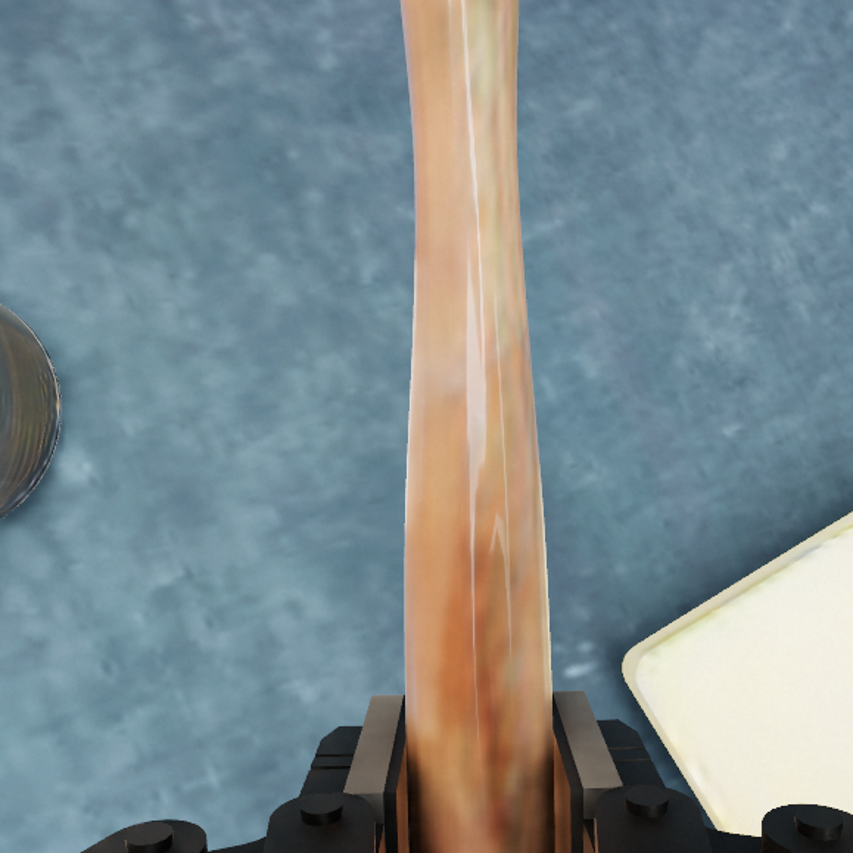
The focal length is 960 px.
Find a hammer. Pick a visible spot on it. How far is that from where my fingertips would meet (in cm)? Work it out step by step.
Where the fingertips would meet: at (479, 768), depth ≈ 15.0 cm
Hammer: at (463, 224), depth ≈ 12.7 cm
Ahead = object depth - fingertip depth = 12.7 - 15.0 = -2.3 cm
Right of the fingertips ≈ -0.2 cm
Down from the fingertips ≈ -7.9 cm
Straight-line distance = sqrt(ahead^2 + right^2 + down^2) = sqrt((-2.3)^2 + (-0.2)^2 + (-7.9)^2) = 8.2 cm
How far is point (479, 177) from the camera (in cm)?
12.8
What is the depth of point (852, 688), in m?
0.270
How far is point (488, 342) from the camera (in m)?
0.127
